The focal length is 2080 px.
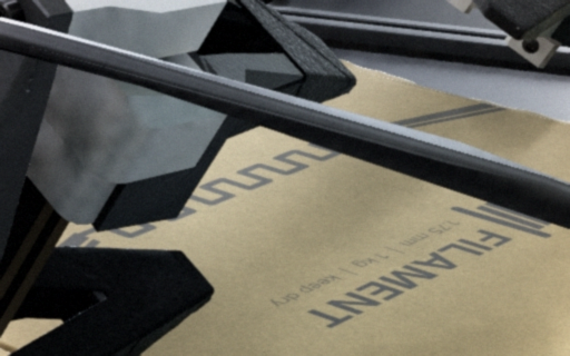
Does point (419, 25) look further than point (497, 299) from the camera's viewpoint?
Yes

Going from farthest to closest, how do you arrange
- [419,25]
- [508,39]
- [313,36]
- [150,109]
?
[419,25] > [508,39] > [313,36] > [150,109]

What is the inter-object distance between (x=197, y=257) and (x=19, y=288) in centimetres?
16.7

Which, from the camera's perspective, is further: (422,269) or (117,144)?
(422,269)

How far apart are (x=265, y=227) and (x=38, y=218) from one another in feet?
0.66

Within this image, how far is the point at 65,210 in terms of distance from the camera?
315 mm

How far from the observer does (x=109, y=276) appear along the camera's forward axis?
1.367 feet

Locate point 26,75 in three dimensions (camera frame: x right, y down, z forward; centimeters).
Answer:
(-3.6, -1.4, 28.7)

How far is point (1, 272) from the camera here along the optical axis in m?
0.33

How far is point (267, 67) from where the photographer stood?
1.155 ft

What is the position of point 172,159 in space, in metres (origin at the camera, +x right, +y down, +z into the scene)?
(-0.017, -0.003, 0.315)

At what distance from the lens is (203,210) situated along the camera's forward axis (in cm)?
53.5

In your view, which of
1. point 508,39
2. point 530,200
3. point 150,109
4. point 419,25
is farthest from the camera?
point 419,25

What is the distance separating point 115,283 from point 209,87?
0.22m

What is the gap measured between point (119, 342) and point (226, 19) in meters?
0.07

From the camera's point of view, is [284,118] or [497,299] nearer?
[284,118]

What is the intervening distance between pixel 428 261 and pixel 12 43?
29.5 cm

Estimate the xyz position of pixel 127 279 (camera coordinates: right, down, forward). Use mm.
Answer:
(-32, 20, 418)

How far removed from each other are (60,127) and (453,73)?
569 millimetres

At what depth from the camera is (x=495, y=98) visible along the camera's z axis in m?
0.84

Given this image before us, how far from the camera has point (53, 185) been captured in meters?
0.32

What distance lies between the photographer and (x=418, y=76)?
86.6 cm

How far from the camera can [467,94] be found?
84.4 cm
